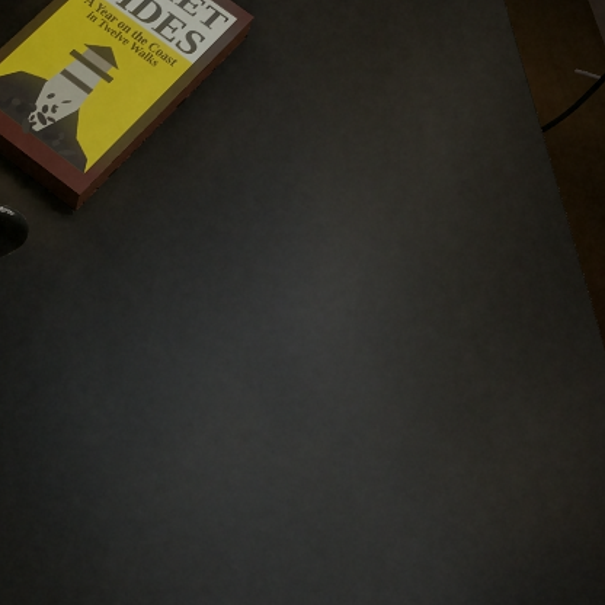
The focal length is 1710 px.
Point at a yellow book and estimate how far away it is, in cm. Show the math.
Pixel: (156, 50)
Opposite edges: (43, 10), (161, 125)
Size in pixels = √((161 - 43)² + (125 - 10)²) = 165 px
Physical size ≈ 10.7 cm
Distance = focal length × physical size / size in pixels = 1710 × 10.7 / 165 = 110.9 cm
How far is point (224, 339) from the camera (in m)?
1.023
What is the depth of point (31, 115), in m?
1.059
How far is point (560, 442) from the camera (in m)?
1.020
